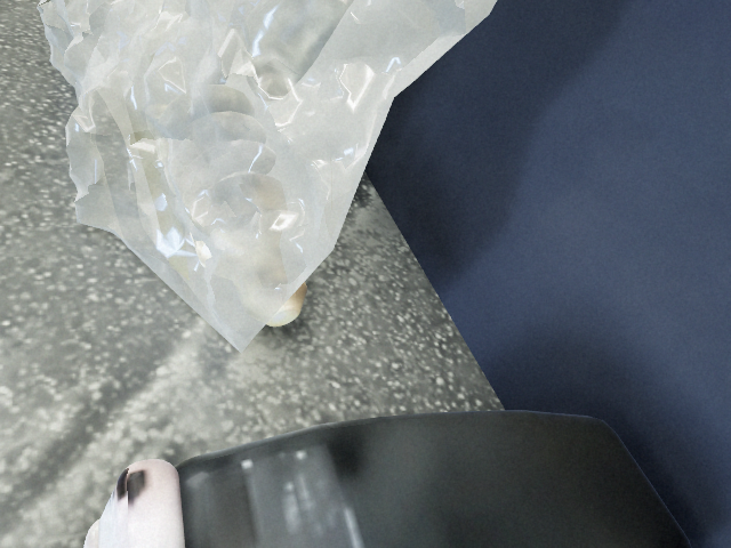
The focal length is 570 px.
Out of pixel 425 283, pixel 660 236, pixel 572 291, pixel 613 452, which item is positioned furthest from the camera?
pixel 425 283

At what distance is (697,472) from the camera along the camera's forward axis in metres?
0.172

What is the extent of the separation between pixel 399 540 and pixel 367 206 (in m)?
0.223

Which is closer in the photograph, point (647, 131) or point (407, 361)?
point (647, 131)

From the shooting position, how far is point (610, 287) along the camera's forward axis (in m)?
0.196

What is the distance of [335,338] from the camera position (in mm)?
240

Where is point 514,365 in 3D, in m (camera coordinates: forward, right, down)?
(0.238, 0.062, 0.038)

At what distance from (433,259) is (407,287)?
0.020 metres

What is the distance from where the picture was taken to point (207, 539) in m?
0.108

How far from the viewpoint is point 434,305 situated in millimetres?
276

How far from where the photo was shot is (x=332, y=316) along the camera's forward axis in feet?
0.815

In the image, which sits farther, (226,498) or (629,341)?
(629,341)

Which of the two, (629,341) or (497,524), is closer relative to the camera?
(497,524)

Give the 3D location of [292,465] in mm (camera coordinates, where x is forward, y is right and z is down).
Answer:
(118, -15, 40)

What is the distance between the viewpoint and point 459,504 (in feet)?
0.398

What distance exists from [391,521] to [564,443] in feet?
0.191

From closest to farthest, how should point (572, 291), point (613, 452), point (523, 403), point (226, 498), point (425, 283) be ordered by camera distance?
point (226, 498), point (613, 452), point (572, 291), point (523, 403), point (425, 283)

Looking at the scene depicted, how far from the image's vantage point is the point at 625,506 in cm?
14.2

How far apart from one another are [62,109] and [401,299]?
0.636ft

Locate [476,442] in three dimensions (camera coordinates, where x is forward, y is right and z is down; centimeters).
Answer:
(13.6, 2.6, 4.0)

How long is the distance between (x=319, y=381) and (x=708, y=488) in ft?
0.434

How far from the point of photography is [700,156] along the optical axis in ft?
0.549
